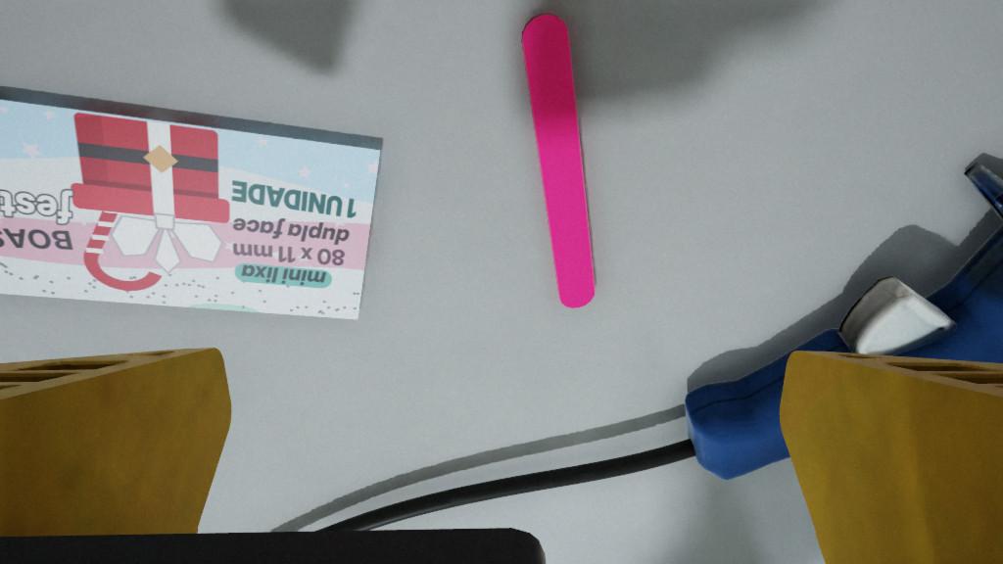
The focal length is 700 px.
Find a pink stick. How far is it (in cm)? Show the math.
Position in the image: (547, 98)
Opposite edges: (538, 163), (581, 157)
Apparent size = √((581 - 538)² + (163 - 157)²) = 43 px
Real size ≈ 1.0 cm
Distance from the camera = focal length · real size / apparent size = 700 · 1.0 / 43 = 16.3 cm
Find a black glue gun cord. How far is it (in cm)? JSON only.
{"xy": [595, 469], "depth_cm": 22.6}
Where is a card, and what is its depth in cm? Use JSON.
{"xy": [161, 200], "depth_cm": 15.7}
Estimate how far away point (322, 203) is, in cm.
16.3
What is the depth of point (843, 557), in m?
0.099
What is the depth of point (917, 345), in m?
0.200
